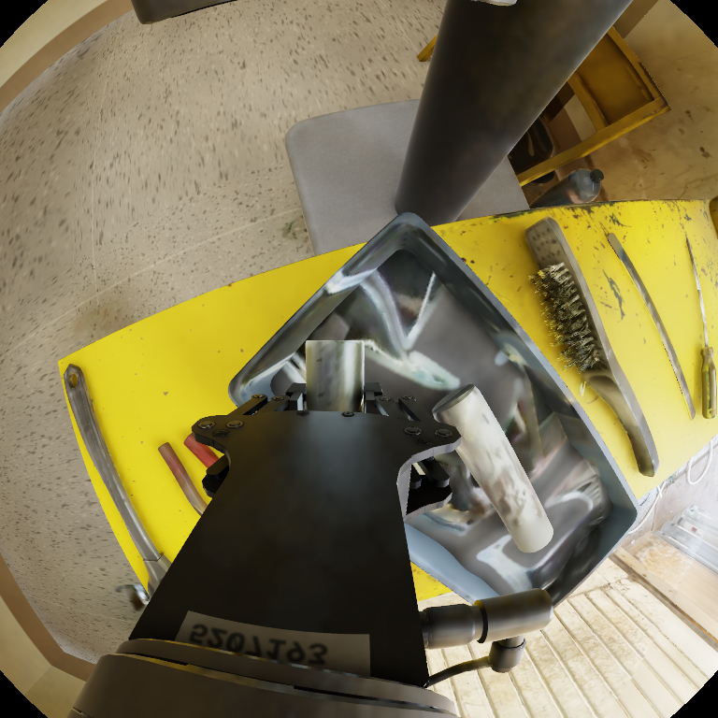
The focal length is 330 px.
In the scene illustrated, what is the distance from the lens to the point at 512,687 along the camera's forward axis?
1.403 ft

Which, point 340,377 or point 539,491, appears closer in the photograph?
point 340,377

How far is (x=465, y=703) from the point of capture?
41.0cm

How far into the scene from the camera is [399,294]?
21.4cm

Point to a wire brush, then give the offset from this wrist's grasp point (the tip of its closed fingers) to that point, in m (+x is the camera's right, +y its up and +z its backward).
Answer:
[598, 365], offset (0.236, 0.014, -0.074)

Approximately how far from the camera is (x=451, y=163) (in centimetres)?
33.8

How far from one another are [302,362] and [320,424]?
11.6 cm

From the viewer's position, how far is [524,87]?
183 mm

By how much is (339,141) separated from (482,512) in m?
0.69

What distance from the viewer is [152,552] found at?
0.27 meters

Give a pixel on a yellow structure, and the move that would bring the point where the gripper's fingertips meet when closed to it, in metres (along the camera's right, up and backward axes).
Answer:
(607, 83), offset (0.586, 0.657, -0.228)

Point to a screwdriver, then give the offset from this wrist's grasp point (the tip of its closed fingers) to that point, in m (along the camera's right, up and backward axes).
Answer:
(710, 397), offset (0.504, -0.034, -0.089)

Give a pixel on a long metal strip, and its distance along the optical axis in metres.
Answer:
(632,273), 0.281 metres

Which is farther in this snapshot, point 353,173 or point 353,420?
point 353,173

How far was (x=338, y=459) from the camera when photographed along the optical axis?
8.5 cm

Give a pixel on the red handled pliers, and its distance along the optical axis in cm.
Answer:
(179,471), 27.2 cm

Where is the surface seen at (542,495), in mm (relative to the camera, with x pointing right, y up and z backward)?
(150, -112, -222)

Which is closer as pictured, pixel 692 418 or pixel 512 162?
pixel 692 418

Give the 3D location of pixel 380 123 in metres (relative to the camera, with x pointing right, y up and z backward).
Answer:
(0.045, 0.505, -0.577)

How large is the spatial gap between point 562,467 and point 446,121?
13.84 inches

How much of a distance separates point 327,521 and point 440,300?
0.18 meters

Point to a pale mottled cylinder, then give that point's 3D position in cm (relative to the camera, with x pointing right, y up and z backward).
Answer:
(498,478), at (8.7, -7.4, -18.2)

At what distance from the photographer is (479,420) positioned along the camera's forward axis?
18.2cm
